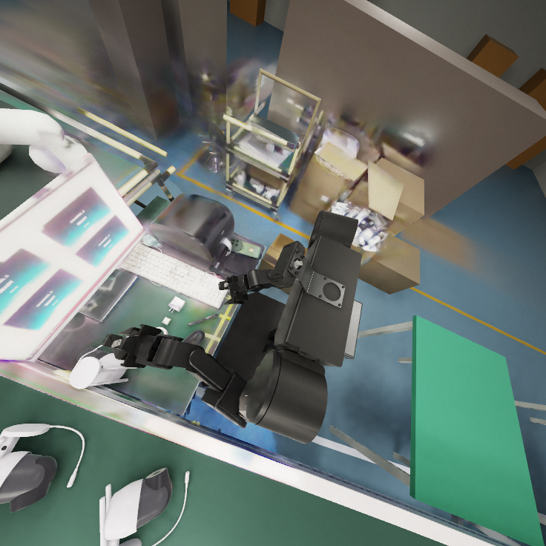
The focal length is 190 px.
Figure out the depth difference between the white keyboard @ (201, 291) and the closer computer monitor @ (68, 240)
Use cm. approximately 28.7 cm
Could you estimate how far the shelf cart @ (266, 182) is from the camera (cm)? approximately 189.6 cm
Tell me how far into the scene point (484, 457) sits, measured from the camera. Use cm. approximately 81.2 cm
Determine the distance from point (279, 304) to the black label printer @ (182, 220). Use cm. approximately 88.7 cm
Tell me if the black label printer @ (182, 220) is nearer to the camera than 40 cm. no
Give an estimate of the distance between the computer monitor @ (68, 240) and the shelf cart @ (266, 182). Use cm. approximately 165.8 cm
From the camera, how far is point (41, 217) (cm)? approximately 47.0 cm
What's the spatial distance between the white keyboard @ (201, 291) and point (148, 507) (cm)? approximately 60.9 cm
